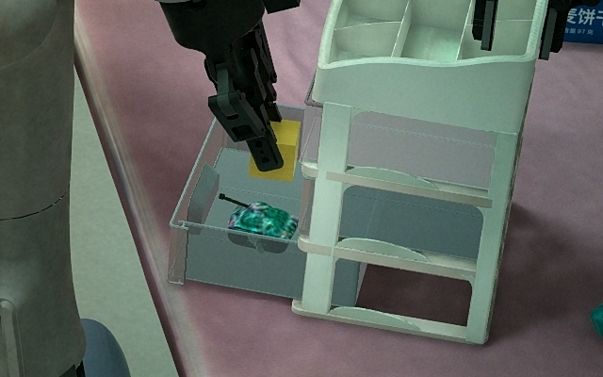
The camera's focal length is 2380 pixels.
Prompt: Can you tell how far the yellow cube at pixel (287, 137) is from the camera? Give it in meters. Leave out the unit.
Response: 1.89

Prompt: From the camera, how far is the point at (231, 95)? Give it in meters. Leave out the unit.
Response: 1.81

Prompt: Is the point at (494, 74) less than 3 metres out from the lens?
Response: yes

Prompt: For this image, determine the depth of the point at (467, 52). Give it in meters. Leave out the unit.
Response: 1.72

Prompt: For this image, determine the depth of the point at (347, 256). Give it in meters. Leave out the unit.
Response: 1.75

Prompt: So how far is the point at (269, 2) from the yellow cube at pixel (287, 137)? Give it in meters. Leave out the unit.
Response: 0.15

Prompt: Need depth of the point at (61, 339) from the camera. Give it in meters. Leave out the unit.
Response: 1.66

